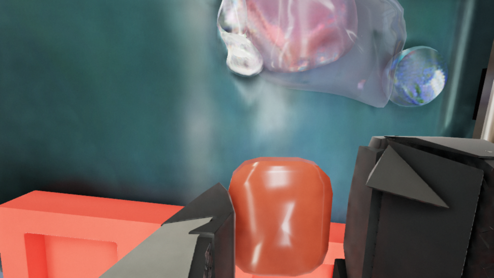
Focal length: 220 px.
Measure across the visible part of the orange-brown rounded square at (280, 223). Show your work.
Real size ≈ 3.9 cm
Endpoints: (280, 157), (280, 276)
Size in pixels = 276 - 157 = 119 px
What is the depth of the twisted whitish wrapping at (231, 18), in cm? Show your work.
Real size ≈ 1.5 cm
Endpoints: (217, 18), (244, 18)
Size in pixels = 244 - 217 = 27 px
Depth = focal length * real size / size in pixels = 220 * 1.5 / 27 = 12.2 cm
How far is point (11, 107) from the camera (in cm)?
13.0
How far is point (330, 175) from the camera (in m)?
0.138
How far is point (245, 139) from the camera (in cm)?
13.4
